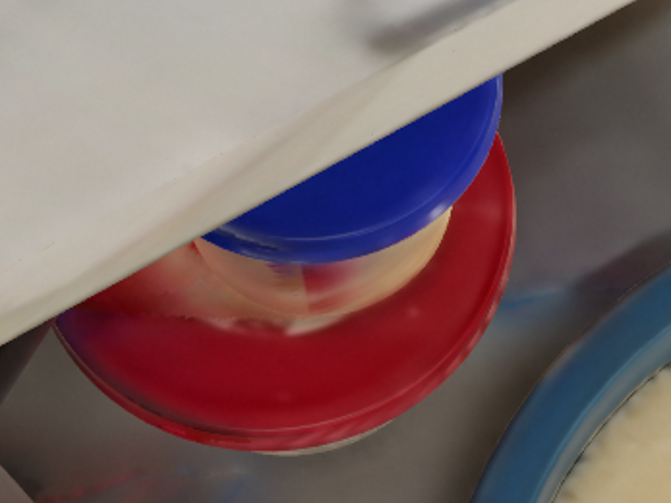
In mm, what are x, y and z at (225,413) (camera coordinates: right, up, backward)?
(-33, -48, -436)

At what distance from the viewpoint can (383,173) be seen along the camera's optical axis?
369mm

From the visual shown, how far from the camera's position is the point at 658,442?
44.4cm

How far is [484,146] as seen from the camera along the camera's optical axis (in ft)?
1.24

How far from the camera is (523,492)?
0.41 m

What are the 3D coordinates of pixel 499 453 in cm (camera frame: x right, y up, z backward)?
(4.8, -6.0, -41.9)

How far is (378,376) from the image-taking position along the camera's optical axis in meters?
0.44

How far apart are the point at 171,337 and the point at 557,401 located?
120 millimetres

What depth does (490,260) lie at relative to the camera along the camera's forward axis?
0.45m

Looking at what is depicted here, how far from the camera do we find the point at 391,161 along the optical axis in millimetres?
371

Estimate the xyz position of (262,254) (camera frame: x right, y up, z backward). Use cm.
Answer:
(-1.9, -0.1, -36.9)

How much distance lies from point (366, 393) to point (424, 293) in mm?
37

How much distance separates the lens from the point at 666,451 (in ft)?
1.45

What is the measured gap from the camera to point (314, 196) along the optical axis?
1.207 ft
